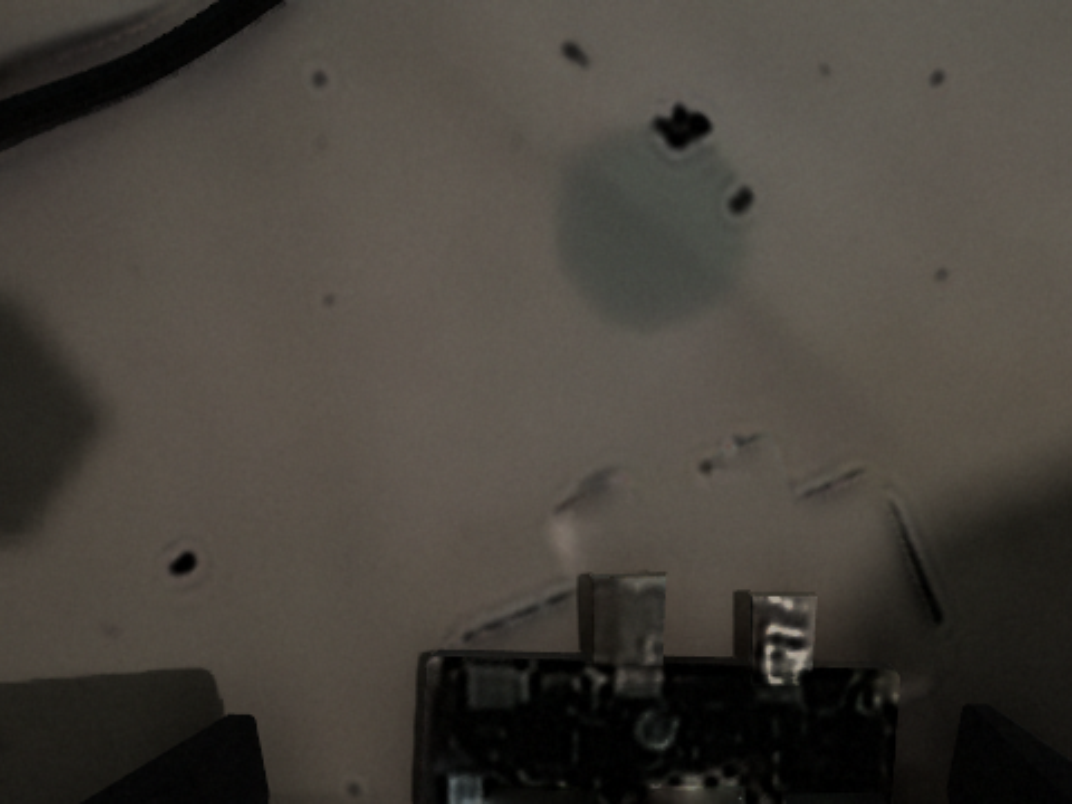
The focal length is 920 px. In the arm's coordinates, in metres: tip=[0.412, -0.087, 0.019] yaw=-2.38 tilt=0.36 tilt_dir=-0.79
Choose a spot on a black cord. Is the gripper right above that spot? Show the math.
Black cord: at (137, 72)
Spot straight below the gripper: (614, 704)
Offset right in the picture ≈ -0.064 m
Offset up in the picture ≈ 0.083 m
Picture right, in the arm's axes = (cos(yaw), sin(yaw)) = (cos(-2.38), sin(-2.38)) = (-0.724, -0.690)
Picture up, in the arm's axes = (-sin(yaw), cos(yaw)) = (0.690, -0.724)
Move = offset right × picture right + offset up × picture up = -0.064 × (-0.724, -0.690) + 0.083 × (0.690, -0.724) = (0.104, -0.016) m
Target = tip + move = (0.412, -0.087) + (0.104, -0.016) = (0.516, -0.103) m
Length of the move = √(0.104² + (-0.016)²) = 0.105 m
Lined up (within 0.02 m)? 0.105 ≥ 0.02, so no
